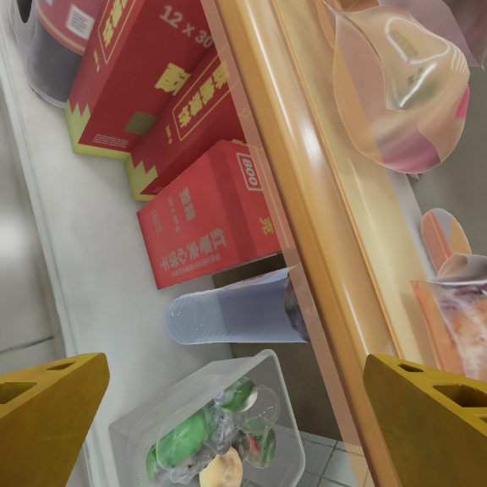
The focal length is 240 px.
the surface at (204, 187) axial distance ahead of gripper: 21 centimeters
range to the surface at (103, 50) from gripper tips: 32 centimeters
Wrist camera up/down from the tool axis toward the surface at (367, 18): up
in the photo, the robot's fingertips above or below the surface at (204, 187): below
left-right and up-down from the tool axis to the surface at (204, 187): left by 4 centimeters / up by 4 centimeters
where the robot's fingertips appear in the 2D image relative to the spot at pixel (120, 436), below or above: above
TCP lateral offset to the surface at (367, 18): right by 7 centimeters
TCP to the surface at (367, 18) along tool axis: 9 centimeters
